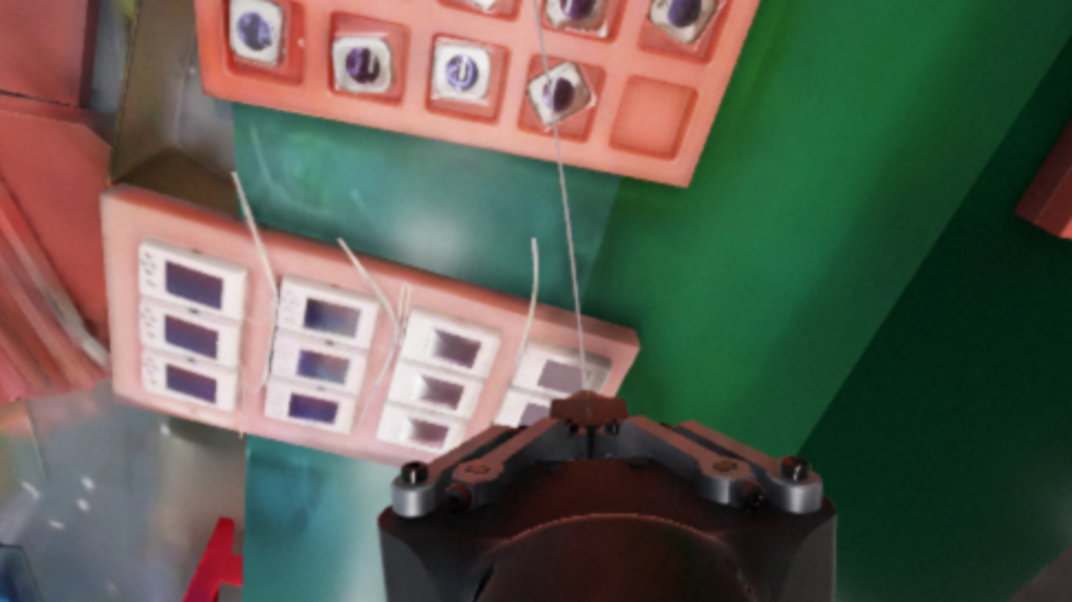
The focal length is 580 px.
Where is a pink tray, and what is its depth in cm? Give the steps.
Pixel: (329, 323)
Endpoints: (105, 277), (619, 386)
Size in pixels = √((619 - 105)² + (386 - 277)²) = 525 px
Real size ≈ 48.1 cm
Distance = focal length × real size / size in pixels = 580 × 48.1 / 525 = 53.1 cm
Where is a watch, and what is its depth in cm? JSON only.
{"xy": [567, 9], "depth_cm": 41.6}
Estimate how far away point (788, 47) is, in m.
0.45
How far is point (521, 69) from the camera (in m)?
0.43
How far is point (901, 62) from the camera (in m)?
0.46
